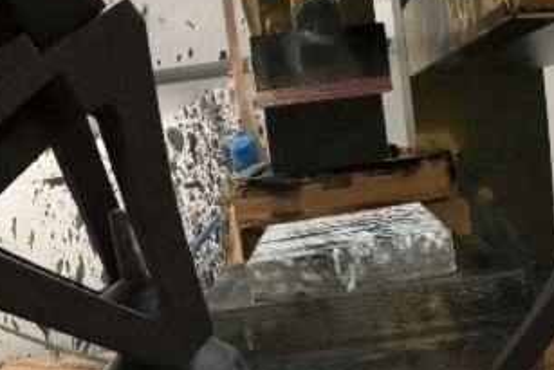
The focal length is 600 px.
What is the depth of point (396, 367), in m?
0.249
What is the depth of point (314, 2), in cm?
26.5
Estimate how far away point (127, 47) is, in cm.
10.2
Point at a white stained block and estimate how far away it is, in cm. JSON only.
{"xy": [296, 268], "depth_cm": 26.3}
